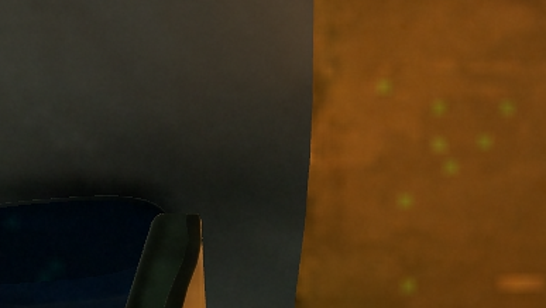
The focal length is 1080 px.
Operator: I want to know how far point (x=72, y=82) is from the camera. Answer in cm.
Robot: Approximately 27.0 cm.
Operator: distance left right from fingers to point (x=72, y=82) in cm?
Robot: 8.5 cm to the left.
